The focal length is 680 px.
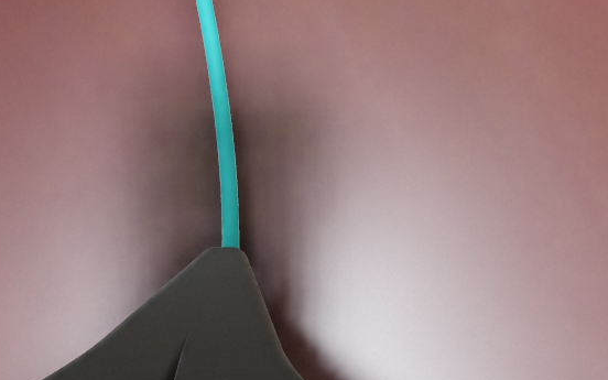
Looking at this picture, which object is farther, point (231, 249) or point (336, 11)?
point (336, 11)

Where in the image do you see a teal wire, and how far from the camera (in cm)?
(234, 213), 9.2 cm

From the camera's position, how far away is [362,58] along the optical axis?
0.329 feet

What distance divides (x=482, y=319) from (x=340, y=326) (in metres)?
0.02

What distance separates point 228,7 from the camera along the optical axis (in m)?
0.10

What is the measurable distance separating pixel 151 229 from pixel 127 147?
0.041 feet

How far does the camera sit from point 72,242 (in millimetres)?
94

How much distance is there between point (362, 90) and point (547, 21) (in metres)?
0.03

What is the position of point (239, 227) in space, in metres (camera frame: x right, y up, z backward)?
(-0.009, -0.005, -0.095)

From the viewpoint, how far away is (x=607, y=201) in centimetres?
9.6

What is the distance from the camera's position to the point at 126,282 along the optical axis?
93mm

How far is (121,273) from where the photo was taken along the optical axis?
9.3cm

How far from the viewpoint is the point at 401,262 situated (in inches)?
3.71

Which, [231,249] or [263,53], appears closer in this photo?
[231,249]

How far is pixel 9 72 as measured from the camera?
9.9 cm

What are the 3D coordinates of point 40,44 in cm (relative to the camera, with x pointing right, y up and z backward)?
(-3.9, 2.1, -10.0)

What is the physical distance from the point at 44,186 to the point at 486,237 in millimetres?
62
